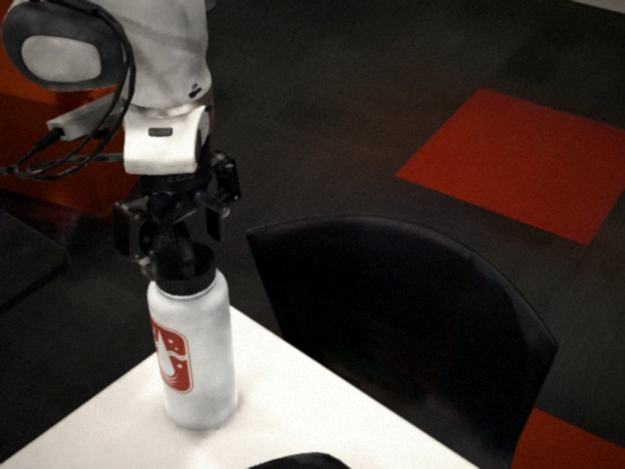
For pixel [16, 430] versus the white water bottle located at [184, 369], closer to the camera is the white water bottle located at [184, 369].
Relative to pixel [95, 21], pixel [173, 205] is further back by 14.6 centimetres.
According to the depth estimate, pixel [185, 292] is 96.9 centimetres from the camera.
